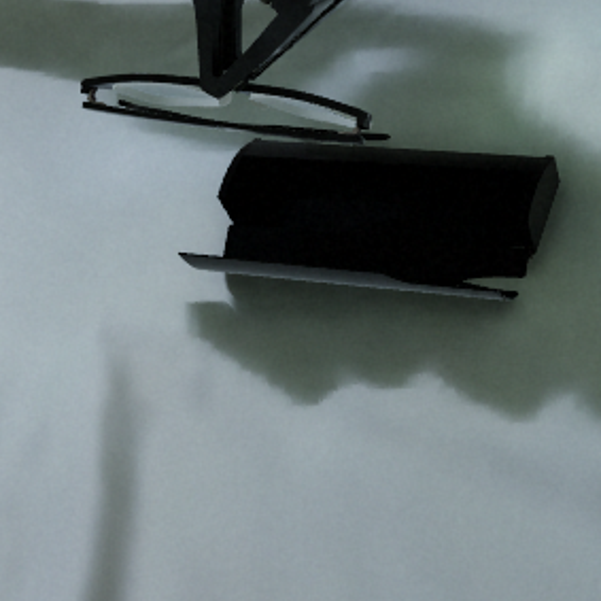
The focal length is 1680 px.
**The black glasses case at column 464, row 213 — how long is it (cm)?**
Approximately 16.6 centimetres

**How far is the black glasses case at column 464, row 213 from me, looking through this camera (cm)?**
Approximately 83.0 centimetres

